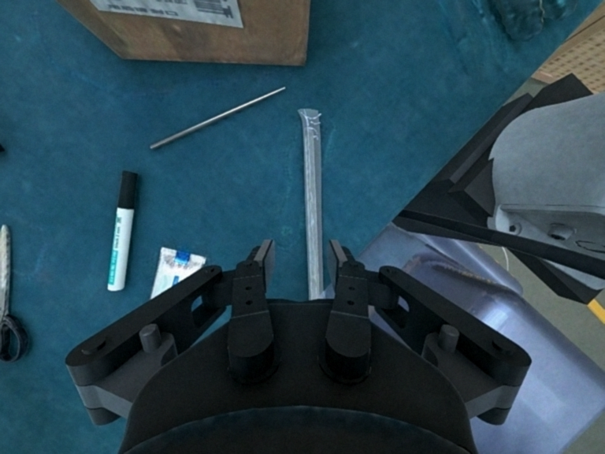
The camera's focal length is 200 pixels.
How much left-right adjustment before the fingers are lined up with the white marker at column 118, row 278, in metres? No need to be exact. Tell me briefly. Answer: Close to 0.22 m to the left.
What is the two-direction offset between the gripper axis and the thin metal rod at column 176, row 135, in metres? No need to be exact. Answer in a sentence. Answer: Move the gripper 0.15 m to the left and 0.10 m up.
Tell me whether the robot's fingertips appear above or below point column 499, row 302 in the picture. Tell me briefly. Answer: In the picture, the robot's fingertips are above point column 499, row 302.
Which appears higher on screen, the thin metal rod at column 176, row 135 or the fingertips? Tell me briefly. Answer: The thin metal rod at column 176, row 135 is higher in the picture.
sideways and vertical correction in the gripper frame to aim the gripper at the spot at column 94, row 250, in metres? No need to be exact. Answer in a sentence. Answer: To line the gripper up with the spot at column 94, row 250 in its own frame, it should move 0.27 m to the left and 0.04 m down.
